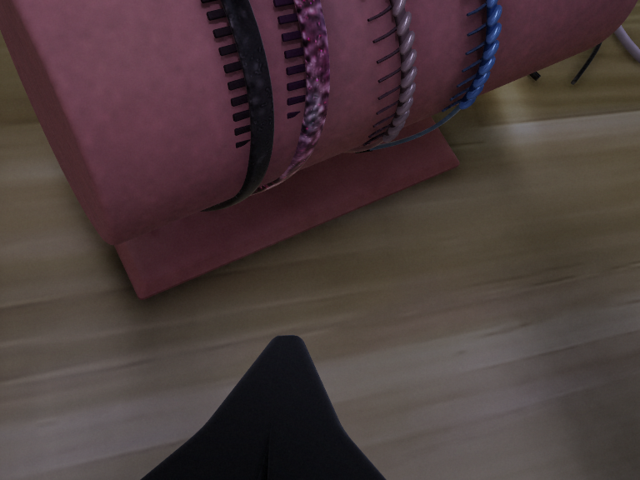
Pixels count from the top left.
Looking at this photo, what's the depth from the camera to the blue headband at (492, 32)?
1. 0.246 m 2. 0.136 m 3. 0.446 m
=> 1.
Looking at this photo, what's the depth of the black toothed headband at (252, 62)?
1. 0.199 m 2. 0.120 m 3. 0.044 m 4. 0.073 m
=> 1.
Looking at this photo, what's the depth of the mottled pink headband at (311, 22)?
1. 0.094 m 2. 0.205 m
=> 2.
